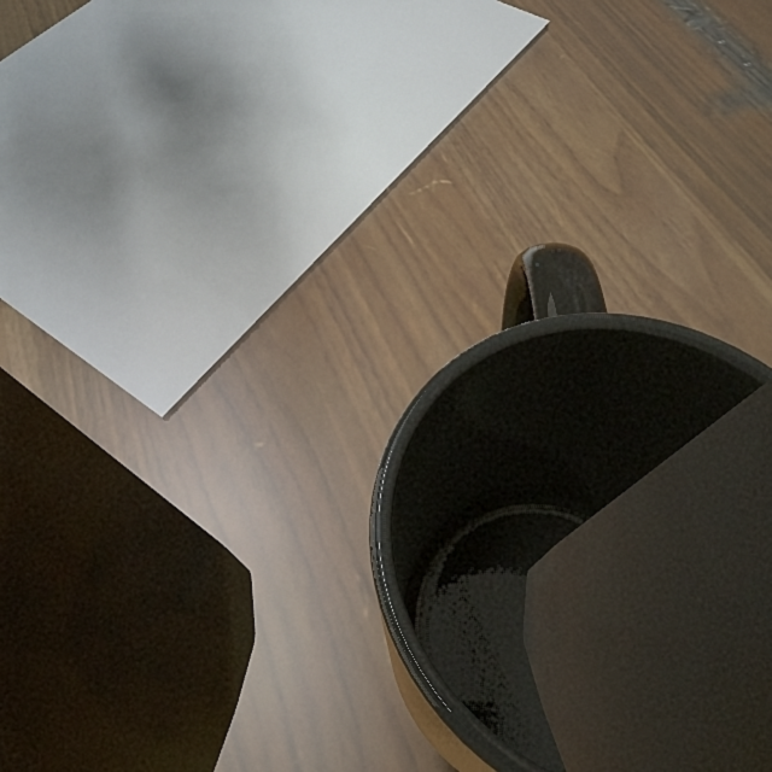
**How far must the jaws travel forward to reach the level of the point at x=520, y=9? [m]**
0.322m.

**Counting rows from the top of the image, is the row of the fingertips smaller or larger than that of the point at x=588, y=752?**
Smaller.

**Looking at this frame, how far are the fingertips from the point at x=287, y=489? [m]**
0.142m.

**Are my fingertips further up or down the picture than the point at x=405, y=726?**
Up.

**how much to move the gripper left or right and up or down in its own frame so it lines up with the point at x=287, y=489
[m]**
0.034m to the left, then 0.045m down.

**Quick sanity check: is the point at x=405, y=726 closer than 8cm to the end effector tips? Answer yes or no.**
No.

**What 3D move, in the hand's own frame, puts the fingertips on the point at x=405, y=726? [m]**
0.005m to the right, then 0.095m down, then 0.076m forward.

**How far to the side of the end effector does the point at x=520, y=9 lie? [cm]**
7.0cm to the right.

